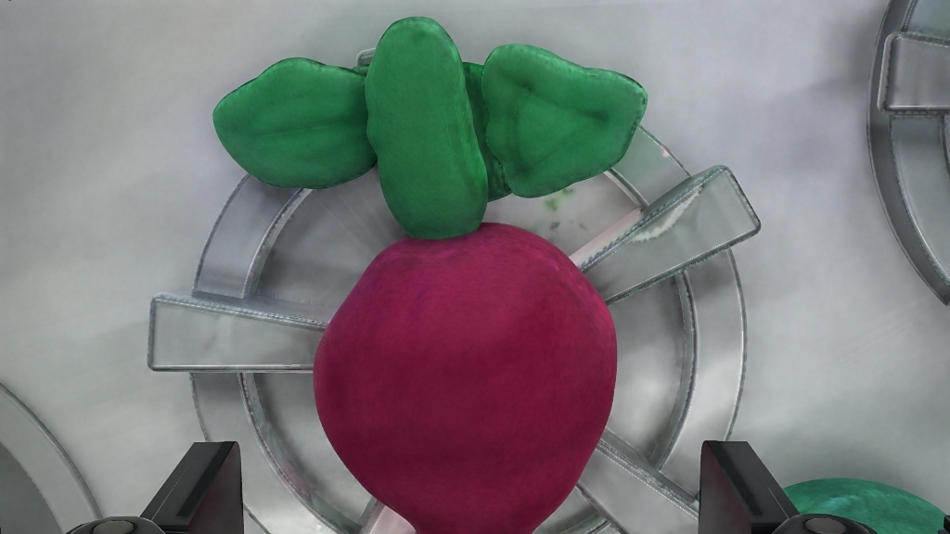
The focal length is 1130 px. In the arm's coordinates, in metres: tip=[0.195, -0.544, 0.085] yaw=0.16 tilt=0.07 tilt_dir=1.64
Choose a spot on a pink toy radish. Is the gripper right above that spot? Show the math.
Pink toy radish: pixel (472, 400)
Spot straight below the gripper: (471, 460)
Error right in the image ≈ 0.001 m
Error up in the image ≈ 0.011 m
Image right, in the arm's axes = (cos(yaw), sin(yaw)) = (cos(0.16), sin(0.16)) = (0.987, 0.159)
Image up, in the arm's axes = (-sin(yaw), cos(yaw)) = (-0.159, 0.987)
Move = error right × image right + error up × image up = 0.001 × (0.987, 0.159) + 0.011 × (-0.159, 0.987) = (-0.001, 0.011) m
Goal = tip + move = (0.195, -0.544) + (-0.001, 0.011) = (0.194, -0.533) m
Distance to move = √((-0.001)² + 0.011²) = 0.011 m
Lined up (within 0.02 m)? 0.011 < 0.02, so yes
